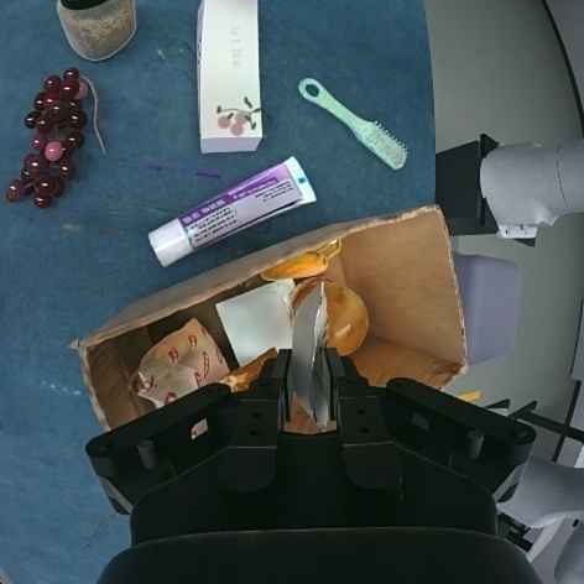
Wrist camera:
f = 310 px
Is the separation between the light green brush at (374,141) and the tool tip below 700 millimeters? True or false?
true
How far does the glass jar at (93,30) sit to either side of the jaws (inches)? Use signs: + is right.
-7.8
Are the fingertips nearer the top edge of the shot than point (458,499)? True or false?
true
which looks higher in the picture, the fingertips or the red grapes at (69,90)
the red grapes at (69,90)
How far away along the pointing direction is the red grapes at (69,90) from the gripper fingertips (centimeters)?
5.8
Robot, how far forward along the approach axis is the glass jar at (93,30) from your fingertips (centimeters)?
5.3
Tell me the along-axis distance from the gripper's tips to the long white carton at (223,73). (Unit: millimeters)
117
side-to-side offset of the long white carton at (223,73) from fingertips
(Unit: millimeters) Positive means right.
-79
